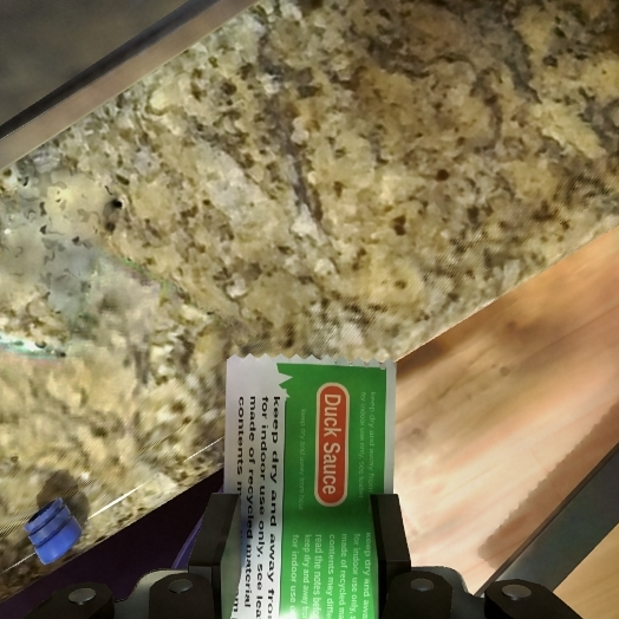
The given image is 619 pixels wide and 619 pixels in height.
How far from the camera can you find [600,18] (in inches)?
15.35

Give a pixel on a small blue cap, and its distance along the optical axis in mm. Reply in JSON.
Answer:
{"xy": [56, 542], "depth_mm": 396}

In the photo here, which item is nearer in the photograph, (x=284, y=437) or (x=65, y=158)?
(x=284, y=437)

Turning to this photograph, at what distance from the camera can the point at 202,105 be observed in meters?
0.40

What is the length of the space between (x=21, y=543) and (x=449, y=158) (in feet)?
0.96

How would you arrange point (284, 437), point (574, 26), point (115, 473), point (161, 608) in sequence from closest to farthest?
point (161, 608)
point (284, 437)
point (574, 26)
point (115, 473)

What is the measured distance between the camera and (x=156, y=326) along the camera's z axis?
0.41 m

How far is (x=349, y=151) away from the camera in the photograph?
0.40 meters

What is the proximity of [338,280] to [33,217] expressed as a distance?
154 millimetres

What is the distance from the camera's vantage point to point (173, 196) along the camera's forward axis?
40.3 centimetres

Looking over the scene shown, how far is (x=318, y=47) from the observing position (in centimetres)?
39.5

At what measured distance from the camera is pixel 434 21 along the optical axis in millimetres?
392

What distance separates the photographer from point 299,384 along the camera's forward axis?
0.667 feet

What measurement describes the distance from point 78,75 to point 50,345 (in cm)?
14.8

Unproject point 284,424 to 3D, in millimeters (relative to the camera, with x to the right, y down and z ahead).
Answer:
(-6, 29, 203)

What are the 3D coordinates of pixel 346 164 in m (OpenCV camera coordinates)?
(0.018, -0.071, 0.399)

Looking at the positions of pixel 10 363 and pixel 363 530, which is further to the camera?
pixel 10 363

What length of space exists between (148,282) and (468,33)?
199mm
